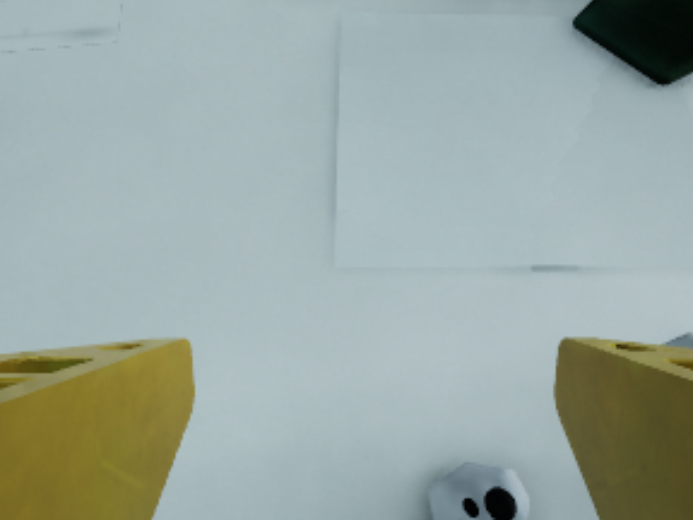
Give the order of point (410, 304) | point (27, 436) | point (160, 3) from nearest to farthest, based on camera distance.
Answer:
point (27, 436)
point (410, 304)
point (160, 3)

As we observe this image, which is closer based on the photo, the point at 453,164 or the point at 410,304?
the point at 410,304

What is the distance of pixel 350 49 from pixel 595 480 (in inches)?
15.10

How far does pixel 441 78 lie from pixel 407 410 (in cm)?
25.9

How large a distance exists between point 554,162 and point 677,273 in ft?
0.367

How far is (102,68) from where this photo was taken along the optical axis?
1.293ft

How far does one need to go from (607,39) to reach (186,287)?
1.293 ft

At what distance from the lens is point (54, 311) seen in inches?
12.85

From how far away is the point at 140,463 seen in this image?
0.077 m

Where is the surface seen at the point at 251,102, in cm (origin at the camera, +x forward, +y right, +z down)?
(38.1, -7.7, -13.1)

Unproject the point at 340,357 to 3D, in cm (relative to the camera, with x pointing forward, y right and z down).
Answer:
(31.4, -0.3, 5.7)

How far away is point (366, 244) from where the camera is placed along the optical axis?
0.336 metres

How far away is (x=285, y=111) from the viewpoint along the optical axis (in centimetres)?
37.7

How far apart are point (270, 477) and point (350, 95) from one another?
0.892ft

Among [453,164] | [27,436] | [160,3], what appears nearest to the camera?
[27,436]

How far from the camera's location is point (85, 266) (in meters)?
0.336

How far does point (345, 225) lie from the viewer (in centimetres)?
34.0

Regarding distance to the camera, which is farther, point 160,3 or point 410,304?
point 160,3

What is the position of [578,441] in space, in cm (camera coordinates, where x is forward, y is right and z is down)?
(8.4, 3.9, 2.9)

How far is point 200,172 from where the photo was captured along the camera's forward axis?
0.359m

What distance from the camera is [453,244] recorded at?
33.5cm

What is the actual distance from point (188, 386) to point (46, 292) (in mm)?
291
